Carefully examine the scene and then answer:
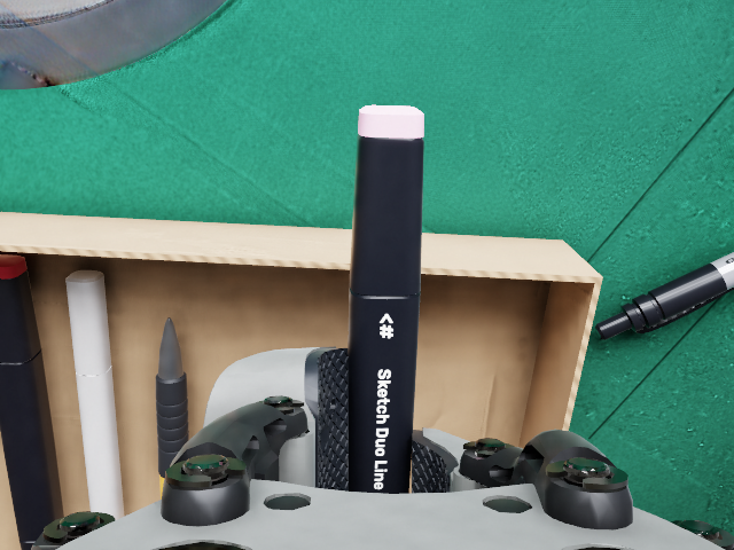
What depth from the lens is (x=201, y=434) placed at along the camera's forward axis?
0.08 meters

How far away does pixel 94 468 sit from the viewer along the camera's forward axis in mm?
244

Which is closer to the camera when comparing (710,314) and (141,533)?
(141,533)

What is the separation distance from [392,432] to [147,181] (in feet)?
0.44

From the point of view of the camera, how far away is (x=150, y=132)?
8.47 inches

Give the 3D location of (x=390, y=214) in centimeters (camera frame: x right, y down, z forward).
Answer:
(0.5, -1.2, 12.3)

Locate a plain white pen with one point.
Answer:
(85, 330)

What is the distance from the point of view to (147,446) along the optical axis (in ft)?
0.83

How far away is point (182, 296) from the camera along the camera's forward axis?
0.762 ft

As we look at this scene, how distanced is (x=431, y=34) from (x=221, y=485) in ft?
0.57

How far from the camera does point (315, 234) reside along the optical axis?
0.22 metres

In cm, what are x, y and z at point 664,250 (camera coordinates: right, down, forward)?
(10.9, -0.9, 22.8)

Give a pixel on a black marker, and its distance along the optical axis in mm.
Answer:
[392, 268], 126 mm

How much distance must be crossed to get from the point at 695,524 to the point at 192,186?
184mm

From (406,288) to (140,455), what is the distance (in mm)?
177

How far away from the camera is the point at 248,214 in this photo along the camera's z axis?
0.23m

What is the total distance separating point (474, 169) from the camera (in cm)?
21.9

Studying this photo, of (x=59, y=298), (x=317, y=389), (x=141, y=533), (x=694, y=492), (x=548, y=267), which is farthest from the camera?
(x=694, y=492)

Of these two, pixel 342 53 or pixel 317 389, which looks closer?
pixel 317 389
